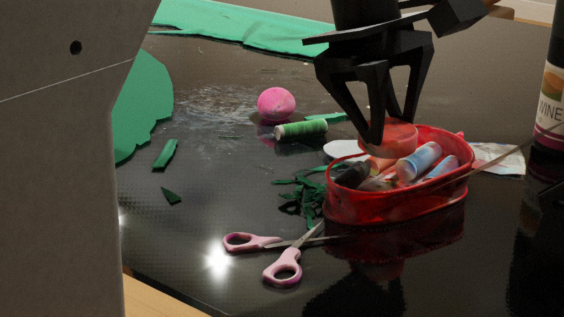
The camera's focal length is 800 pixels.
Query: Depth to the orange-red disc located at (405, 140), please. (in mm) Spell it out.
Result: six hundred eighty-eight millimetres
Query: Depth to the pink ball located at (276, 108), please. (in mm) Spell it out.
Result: eight hundred eighty-three millimetres
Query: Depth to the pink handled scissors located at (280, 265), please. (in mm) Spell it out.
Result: six hundred twenty-three millimetres
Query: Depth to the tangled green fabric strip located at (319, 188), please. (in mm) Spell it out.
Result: seven hundred thirty-six millimetres
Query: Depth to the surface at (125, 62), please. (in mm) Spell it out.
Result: four hundred thirty-eight millimetres
